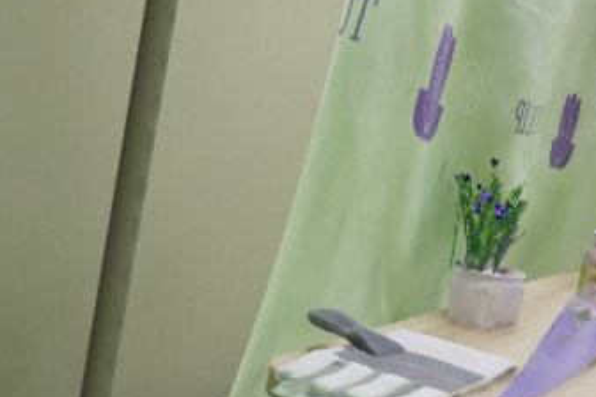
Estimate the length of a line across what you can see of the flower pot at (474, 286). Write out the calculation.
Physical size: about 18.6 cm
Edges: (484, 327), (494, 173)
Size in pixels = sqrt((494 - 484)^2 + (327 - 173)^2) = 154 px
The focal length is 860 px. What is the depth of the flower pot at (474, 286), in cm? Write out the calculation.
Distance from the camera = focal length * physical size / size in pixels = 860 * 18.6 / 154 = 103.9 cm
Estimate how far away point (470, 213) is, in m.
1.071
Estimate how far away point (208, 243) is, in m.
2.283
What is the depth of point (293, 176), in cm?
259.2
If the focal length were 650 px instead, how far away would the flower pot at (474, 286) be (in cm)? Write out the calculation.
Distance from the camera = focal length * physical size / size in pixels = 650 * 18.6 / 154 = 78.5 cm
